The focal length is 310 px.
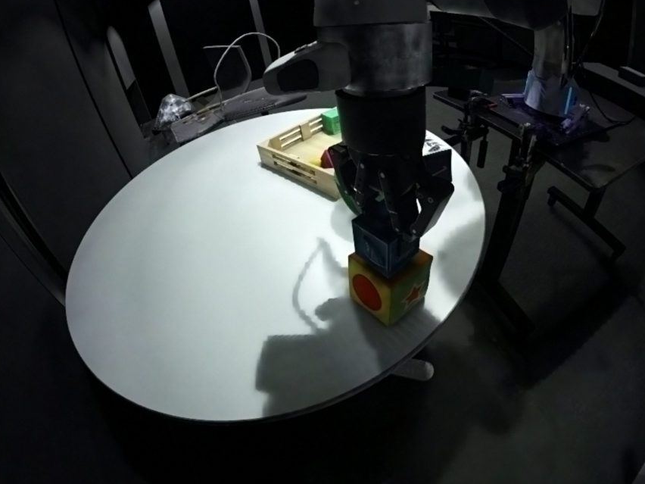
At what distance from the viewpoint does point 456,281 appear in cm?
42.0

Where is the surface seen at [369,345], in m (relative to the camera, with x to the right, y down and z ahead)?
(0.060, 0.130, 0.373)

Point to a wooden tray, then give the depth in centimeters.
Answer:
(291,156), 65.5 centimeters

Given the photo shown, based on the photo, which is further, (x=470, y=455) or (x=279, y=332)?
(x=470, y=455)

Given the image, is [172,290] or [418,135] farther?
[172,290]

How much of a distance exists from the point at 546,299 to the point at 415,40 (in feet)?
4.560

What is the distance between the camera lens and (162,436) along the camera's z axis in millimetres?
832

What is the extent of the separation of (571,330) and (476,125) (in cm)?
96.1

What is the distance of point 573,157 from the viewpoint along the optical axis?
0.527 metres

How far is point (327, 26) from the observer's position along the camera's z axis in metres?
0.176

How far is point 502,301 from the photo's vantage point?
1.050 meters

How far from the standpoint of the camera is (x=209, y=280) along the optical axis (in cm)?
49.5

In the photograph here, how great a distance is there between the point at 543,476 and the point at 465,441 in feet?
1.087

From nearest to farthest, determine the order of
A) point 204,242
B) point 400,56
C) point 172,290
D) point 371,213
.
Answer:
1. point 400,56
2. point 371,213
3. point 172,290
4. point 204,242

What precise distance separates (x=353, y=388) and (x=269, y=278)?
0.221 meters

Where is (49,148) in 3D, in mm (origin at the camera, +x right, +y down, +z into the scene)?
(-980, -334, 773)

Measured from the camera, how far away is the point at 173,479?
2.356ft

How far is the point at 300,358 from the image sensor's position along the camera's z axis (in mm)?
373
